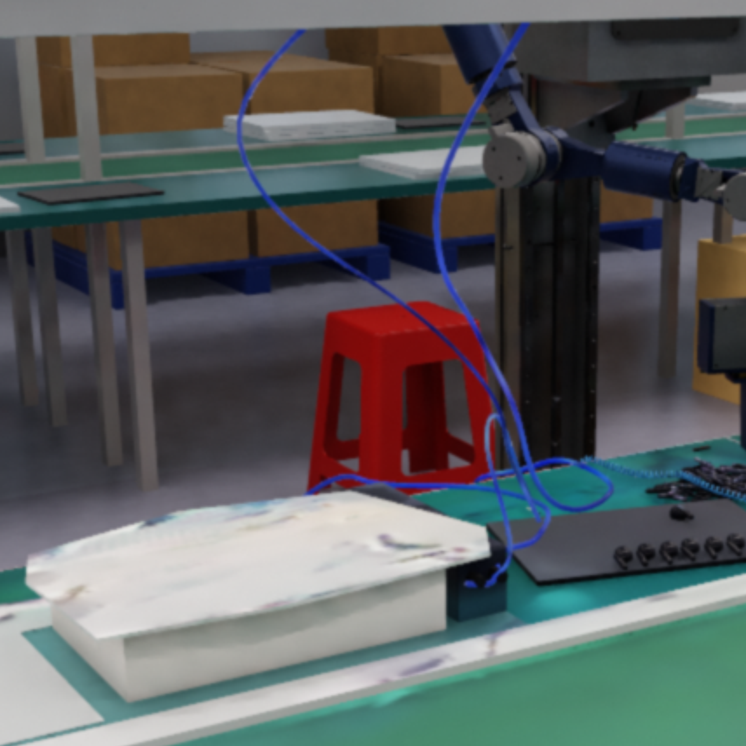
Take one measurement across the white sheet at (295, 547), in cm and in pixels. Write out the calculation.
True size ≈ 39.9 cm
Edges: (40, 594), (455, 519)
Apparent size = √((455 - 40)² + (594 - 519)²) = 422 px
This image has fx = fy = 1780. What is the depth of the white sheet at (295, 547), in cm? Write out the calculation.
Depth = focal length × true size / apparent size = 1780 × 39.9 / 422 = 168.3 cm
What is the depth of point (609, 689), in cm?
154.5
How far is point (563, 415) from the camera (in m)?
2.760
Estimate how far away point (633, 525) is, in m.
1.913
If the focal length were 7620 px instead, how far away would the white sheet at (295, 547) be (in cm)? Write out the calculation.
Depth = focal length × true size / apparent size = 7620 × 39.9 / 422 = 720.5 cm
